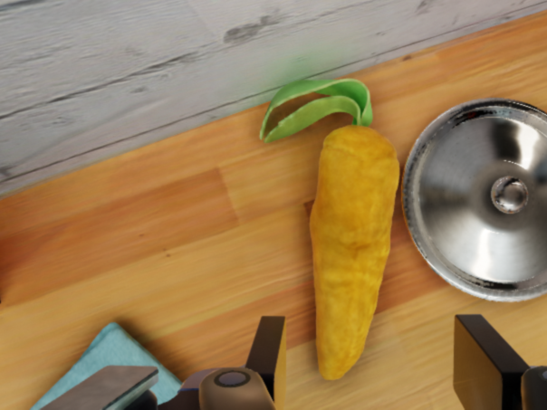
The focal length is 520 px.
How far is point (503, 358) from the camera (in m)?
0.112
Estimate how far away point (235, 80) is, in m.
0.211
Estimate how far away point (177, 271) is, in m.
0.230
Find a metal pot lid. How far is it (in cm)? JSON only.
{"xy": [523, 214], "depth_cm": 24.8}
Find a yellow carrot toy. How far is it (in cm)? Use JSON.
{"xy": [358, 261], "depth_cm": 21.1}
